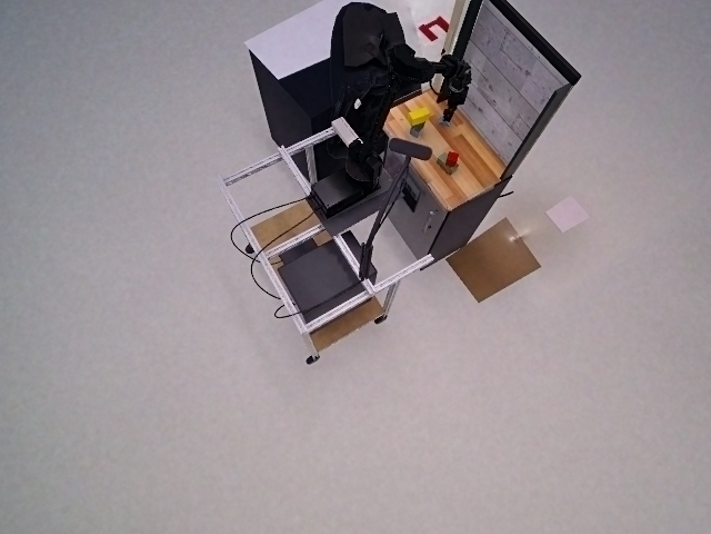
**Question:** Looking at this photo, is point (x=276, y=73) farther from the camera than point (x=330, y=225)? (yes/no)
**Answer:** yes

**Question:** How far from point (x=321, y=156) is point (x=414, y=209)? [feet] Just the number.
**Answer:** 1.4

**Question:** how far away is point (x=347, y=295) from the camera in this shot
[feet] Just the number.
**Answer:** 4.1

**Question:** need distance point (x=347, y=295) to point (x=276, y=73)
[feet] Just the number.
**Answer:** 2.7

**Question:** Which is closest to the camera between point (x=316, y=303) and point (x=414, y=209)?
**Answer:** point (x=316, y=303)

